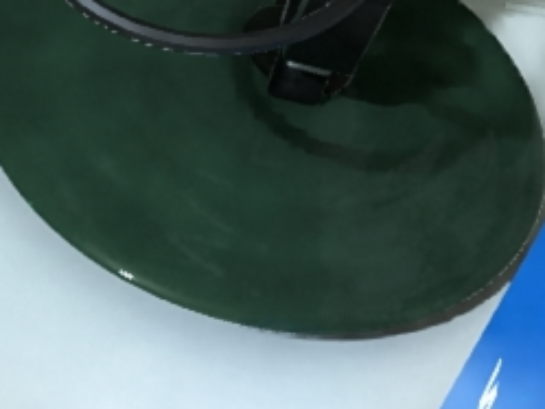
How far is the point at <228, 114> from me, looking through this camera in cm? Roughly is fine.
Approximately 60 cm.
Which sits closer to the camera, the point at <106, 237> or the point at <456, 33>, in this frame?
The closer one is the point at <106, 237>.
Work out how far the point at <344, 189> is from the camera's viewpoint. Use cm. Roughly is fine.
I'd say 60 cm.
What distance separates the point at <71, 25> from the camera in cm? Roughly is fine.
Estimated at 62 cm.
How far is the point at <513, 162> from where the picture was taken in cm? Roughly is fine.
Estimated at 64 cm.
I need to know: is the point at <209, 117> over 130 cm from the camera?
Nope
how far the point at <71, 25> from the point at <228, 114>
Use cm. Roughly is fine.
Roughly 8 cm in a straight line.
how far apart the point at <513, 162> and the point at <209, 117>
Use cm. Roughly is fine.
Close to 14 cm.
